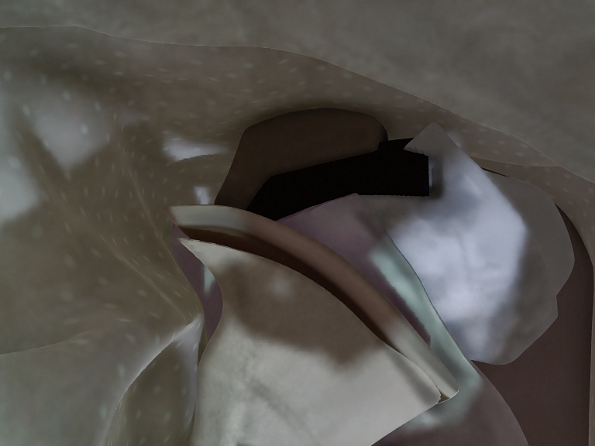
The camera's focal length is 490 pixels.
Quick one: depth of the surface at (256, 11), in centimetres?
approx. 13cm
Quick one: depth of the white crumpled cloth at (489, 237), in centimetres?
approx. 27cm
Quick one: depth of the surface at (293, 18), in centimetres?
approx. 12cm
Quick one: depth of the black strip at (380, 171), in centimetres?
approx. 29cm
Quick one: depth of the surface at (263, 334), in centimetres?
approx. 25cm
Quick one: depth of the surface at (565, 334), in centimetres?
approx. 38cm
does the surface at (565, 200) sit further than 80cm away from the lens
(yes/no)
no
